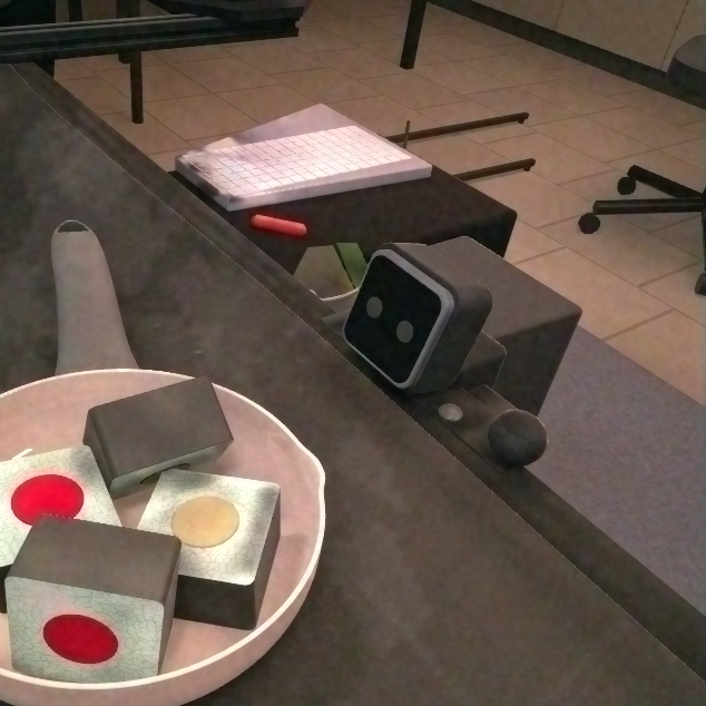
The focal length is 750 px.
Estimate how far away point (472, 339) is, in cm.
28.6
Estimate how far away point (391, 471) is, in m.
0.268
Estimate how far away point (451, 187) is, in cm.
107.6
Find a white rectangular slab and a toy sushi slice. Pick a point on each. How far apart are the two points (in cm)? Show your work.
White rectangular slab: pixel (343, 148), depth ≈ 109.5 cm
Toy sushi slice: pixel (91, 631), depth ≈ 17.8 cm
Gap in the image plane ≈ 47.7 cm
Depth gap = 109.5 - 17.8 = 91.7 cm
Distance = √(gap in the image plane² + depth gap²) = √(47.7² + 91.7²) = 103.4 cm
